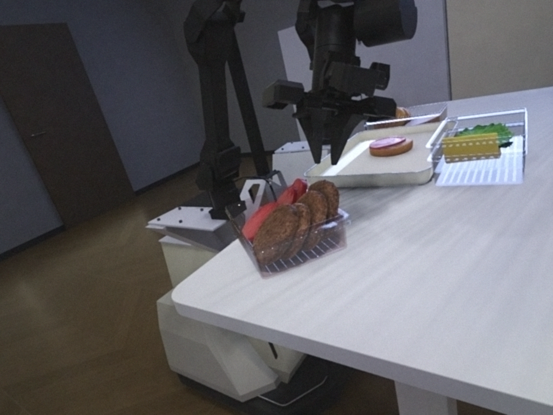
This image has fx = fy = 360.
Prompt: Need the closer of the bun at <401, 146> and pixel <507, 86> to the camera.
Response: The bun at <401, 146>

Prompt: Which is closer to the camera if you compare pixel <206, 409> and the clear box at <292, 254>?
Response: The clear box at <292, 254>

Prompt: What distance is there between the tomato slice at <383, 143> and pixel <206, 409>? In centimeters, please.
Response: 113.1 centimetres

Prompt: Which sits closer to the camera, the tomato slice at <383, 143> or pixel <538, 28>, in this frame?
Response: The tomato slice at <383, 143>

